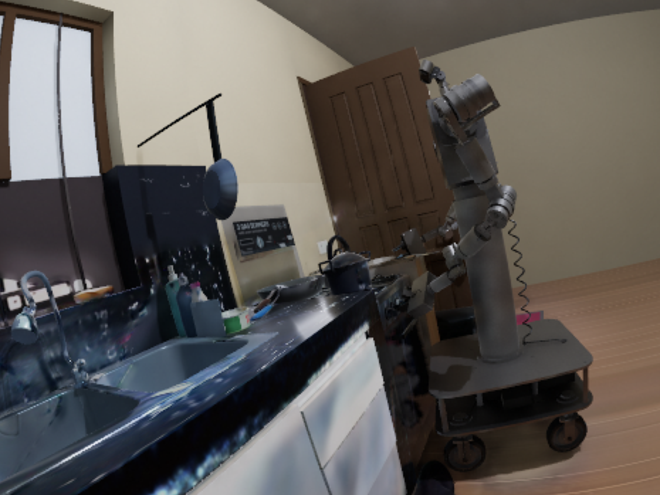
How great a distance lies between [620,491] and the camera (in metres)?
0.76

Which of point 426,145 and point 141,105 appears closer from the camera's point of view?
point 141,105

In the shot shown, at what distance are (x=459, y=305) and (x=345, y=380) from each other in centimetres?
149.6

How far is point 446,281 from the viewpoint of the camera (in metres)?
1.16

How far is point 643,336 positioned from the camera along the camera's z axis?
161.5 centimetres

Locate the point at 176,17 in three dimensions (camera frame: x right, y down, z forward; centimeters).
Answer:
(-70.5, -104.5, 137.6)

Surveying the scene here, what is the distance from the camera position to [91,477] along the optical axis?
0.34 metres

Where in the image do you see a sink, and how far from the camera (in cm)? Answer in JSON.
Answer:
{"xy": [78, 410], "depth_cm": 73.6}

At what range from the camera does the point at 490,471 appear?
45.42 inches

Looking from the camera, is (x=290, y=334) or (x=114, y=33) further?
(x=114, y=33)

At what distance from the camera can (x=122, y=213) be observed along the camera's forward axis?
1.08 m

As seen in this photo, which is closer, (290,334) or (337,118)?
(290,334)

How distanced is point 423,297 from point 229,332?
62.9 centimetres

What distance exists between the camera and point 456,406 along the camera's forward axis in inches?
50.78

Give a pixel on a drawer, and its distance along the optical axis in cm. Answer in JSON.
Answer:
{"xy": [328, 417], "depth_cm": 78.4}

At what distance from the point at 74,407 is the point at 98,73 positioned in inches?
44.32

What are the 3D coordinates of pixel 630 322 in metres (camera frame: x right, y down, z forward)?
(1.972, 0.491, 1.849)

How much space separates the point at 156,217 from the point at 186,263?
0.20 meters

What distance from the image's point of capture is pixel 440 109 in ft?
2.88
